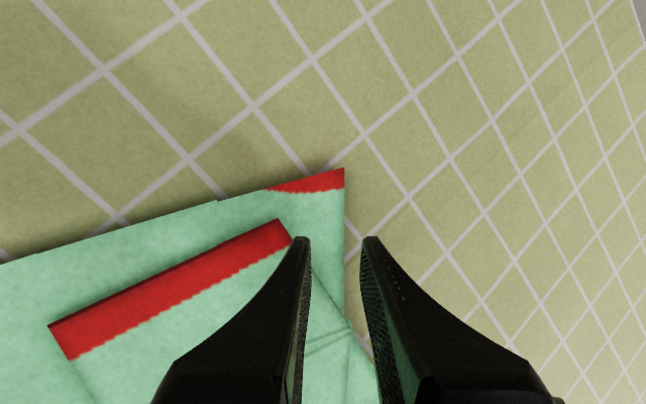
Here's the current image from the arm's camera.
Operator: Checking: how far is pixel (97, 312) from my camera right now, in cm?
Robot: The estimated depth of pixel (97, 312) from the camera is 11.6 centimeters.
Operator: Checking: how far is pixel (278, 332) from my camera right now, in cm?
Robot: The estimated depth of pixel (278, 332) from the camera is 6.5 centimeters.
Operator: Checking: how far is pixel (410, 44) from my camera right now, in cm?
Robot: The estimated depth of pixel (410, 44) from the camera is 16.3 centimeters.
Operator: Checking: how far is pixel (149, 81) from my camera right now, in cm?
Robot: The estimated depth of pixel (149, 81) from the camera is 12.6 centimeters.
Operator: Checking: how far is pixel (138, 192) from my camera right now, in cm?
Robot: The estimated depth of pixel (138, 192) from the camera is 12.9 centimeters.
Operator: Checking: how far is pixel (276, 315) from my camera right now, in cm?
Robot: The estimated depth of pixel (276, 315) from the camera is 7.1 centimeters.
